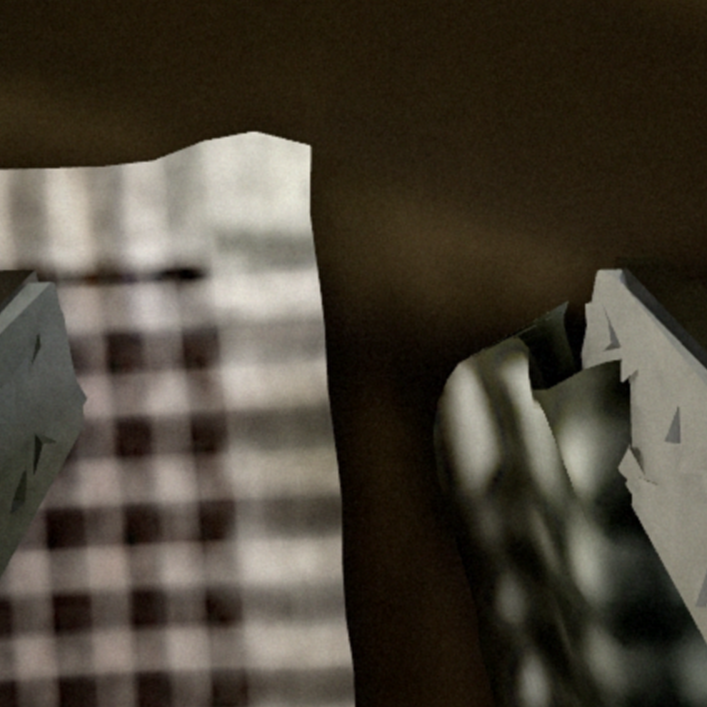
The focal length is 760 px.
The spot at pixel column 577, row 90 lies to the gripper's right.
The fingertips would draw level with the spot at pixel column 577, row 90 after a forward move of 0.031 m.
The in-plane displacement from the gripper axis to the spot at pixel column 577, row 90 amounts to 0.030 m right and 0.018 m up.
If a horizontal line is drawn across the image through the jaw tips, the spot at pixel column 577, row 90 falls above it.
